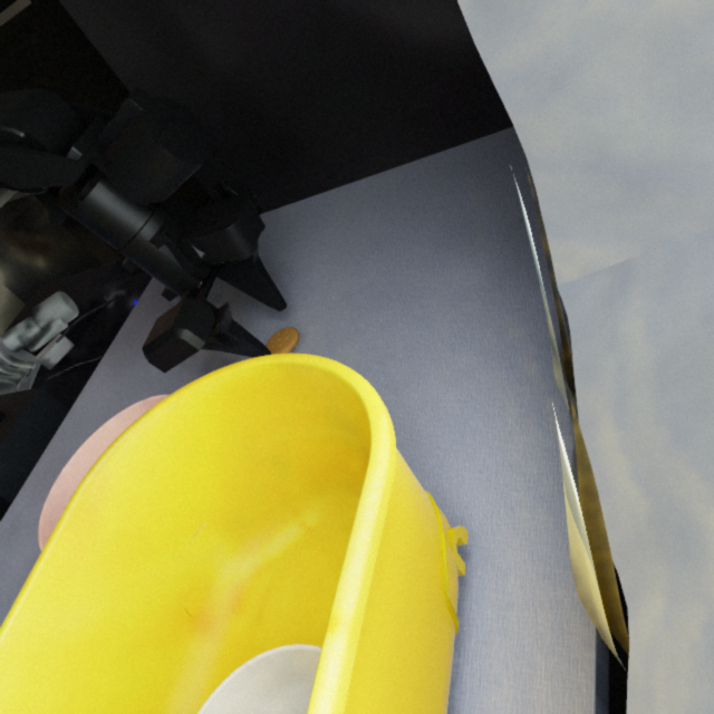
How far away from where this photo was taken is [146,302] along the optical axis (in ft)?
2.870

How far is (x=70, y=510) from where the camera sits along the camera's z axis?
0.378m

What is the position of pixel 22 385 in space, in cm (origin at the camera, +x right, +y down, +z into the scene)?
(-64.2, 5.5, 127.4)

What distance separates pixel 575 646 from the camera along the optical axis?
1.085 ft

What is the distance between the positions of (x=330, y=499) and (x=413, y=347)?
0.151 m

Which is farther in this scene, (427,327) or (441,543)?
(427,327)

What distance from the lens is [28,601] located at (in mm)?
347

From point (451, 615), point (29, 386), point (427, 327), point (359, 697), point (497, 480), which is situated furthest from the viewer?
point (29, 386)

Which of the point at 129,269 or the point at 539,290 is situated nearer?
the point at 539,290

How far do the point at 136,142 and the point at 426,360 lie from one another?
0.880 feet

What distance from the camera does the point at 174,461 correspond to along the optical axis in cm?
42.2

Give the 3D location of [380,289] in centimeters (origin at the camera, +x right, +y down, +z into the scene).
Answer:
(2.3, -6.3, 62.4)

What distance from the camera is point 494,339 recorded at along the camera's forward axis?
0.504m

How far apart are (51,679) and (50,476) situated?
387 mm

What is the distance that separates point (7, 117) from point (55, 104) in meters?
0.039

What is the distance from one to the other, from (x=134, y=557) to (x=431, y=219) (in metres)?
0.421

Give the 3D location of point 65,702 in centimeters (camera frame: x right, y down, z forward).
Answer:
(-15.5, 18.4, 35.3)

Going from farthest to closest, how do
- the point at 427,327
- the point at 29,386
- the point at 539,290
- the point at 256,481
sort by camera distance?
the point at 29,386
the point at 427,327
the point at 539,290
the point at 256,481

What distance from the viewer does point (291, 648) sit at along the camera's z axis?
0.337m

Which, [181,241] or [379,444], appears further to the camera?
[181,241]

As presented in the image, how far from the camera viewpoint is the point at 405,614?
0.293 metres

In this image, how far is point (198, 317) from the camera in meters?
0.525

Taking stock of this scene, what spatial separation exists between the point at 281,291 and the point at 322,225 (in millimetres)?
107
